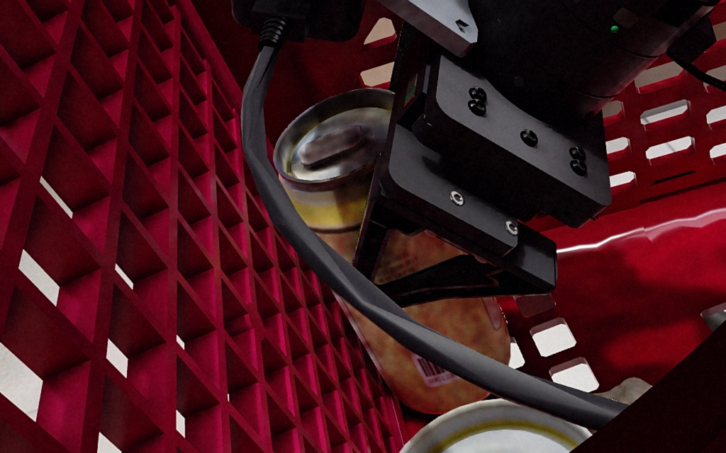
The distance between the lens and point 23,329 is 0.12 m.
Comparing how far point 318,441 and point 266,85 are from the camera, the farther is point 318,441.
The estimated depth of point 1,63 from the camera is 0.14 m.
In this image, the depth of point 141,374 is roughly 0.16 m.
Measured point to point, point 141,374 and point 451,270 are 0.14 m apart.
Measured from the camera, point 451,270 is 0.27 m away.
